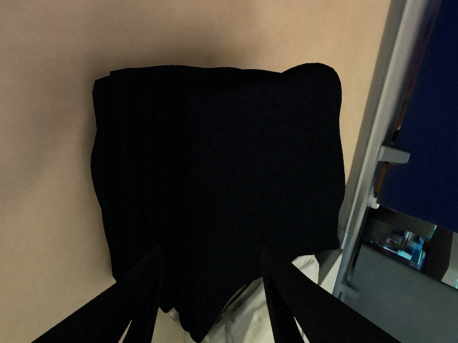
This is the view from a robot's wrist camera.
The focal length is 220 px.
How far is the folded black towel at (237, 142) in front of your fingers, counting only the direction they point? Use a full sentence. -> Only counting the approach direction, the folded black towel at (237, 142) is forward of the fingertip plane by 0.9 inches.
Which is nearer to the fingertips of the gripper, the surface at (291, 2) or the surface at (178, 267)? Use a full sentence. -> Between the surface at (178, 267) and the surface at (291, 2), the end-of-arm tool is nearest to the surface at (178, 267).
What would it take, sideways and vertically, for the arm to point at the folded black towel at (237, 142)? Use a full sentence. -> The gripper is lined up with the folded black towel at (237, 142) once it moves 0.5 inches right and 2.0 inches up.
In this image, how far are the gripper's fingertips from the surface at (320, 200)? Use a full sentence. -> The Euclidean distance from the gripper fingertips to the surface at (320, 200) is 4.6 inches.
